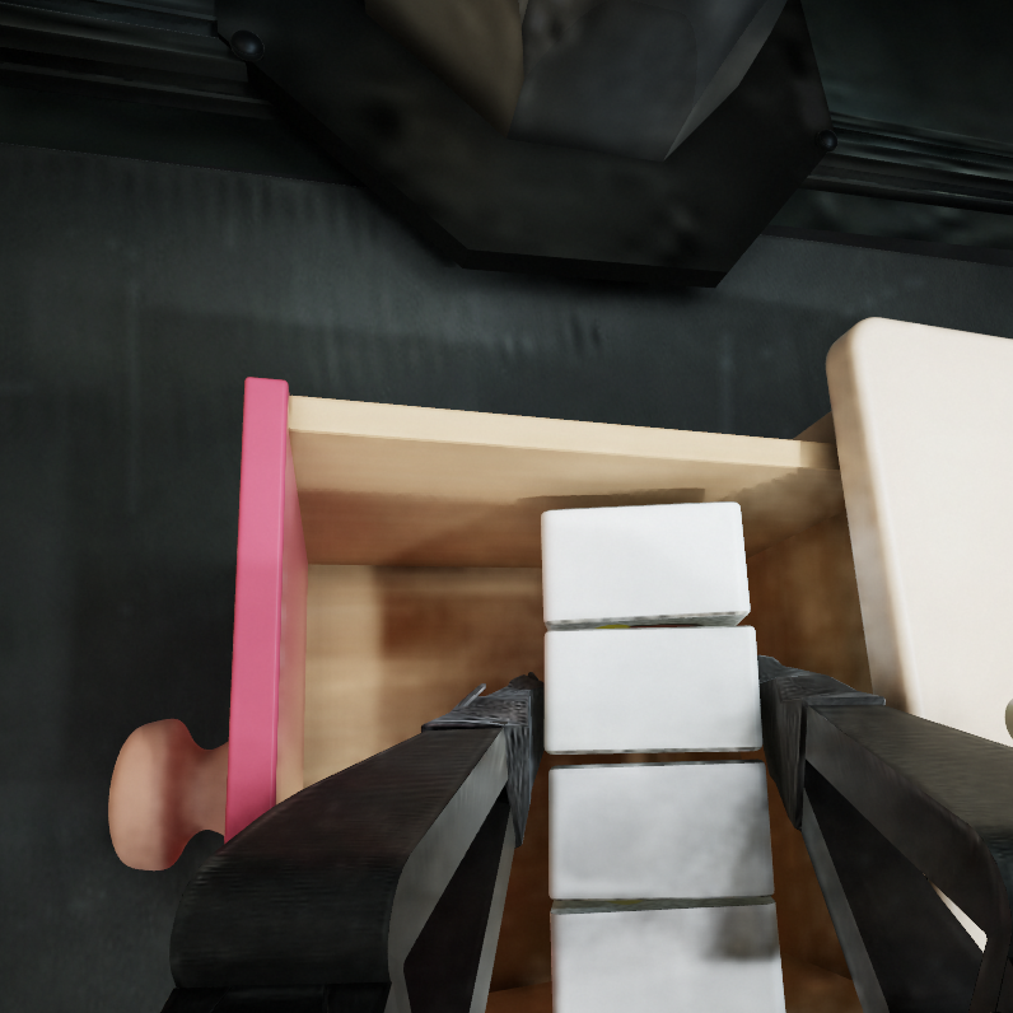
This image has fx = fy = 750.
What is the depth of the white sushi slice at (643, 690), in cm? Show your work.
True span ≈ 3.7 cm
Endpoints: (544, 692), (759, 688)
Span in pixels = √((759 - 544)² + (692 - 688)²) = 215 px
Depth = focal length × true span / span in pixels = 750 × 3.7 / 215 = 12.9 cm
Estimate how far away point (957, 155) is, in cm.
31.6
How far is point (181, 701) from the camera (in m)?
0.177
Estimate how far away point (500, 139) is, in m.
0.224
